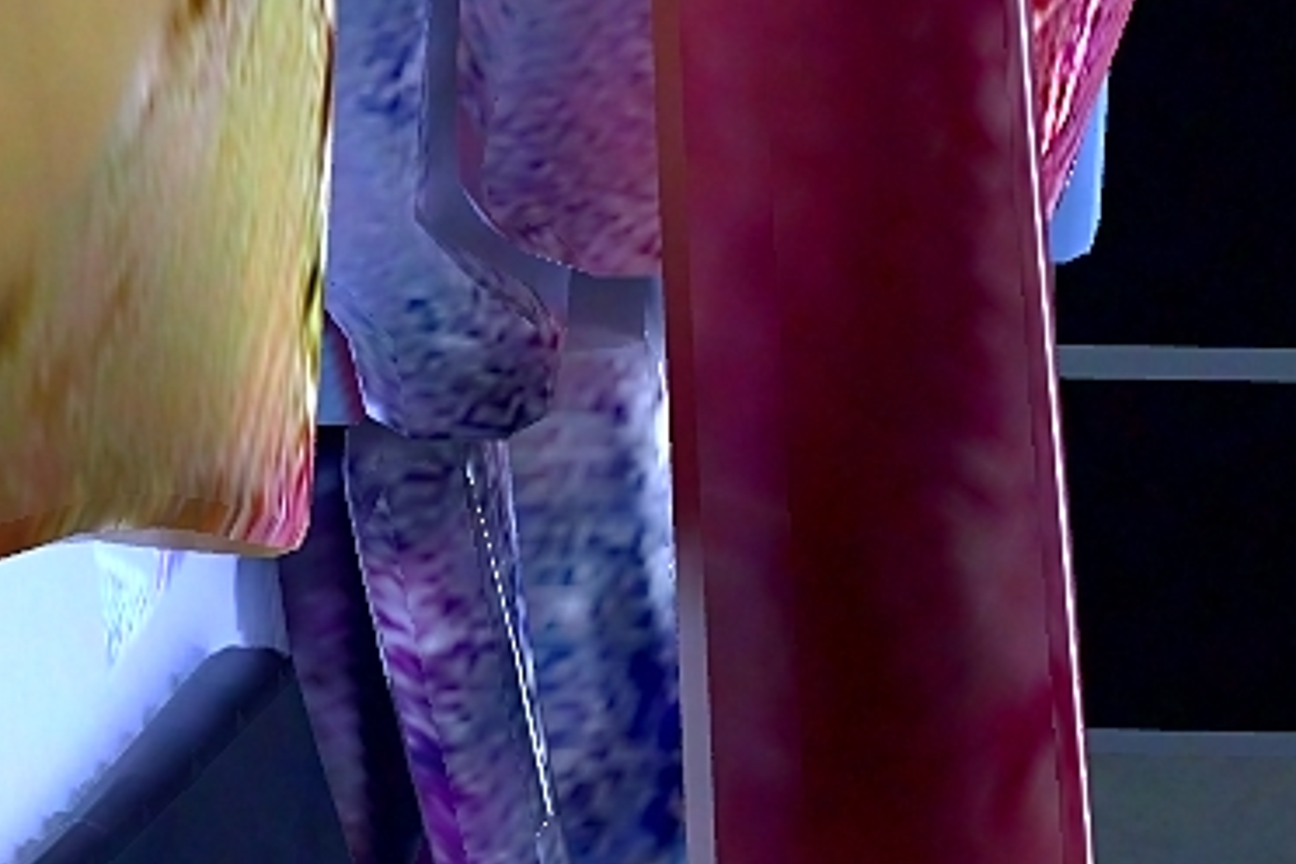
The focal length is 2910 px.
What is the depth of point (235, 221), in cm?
32.9
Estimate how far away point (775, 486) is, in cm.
18.7
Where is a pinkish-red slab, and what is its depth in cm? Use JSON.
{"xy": [823, 454], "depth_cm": 18.8}
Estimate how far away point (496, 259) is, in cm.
64.3
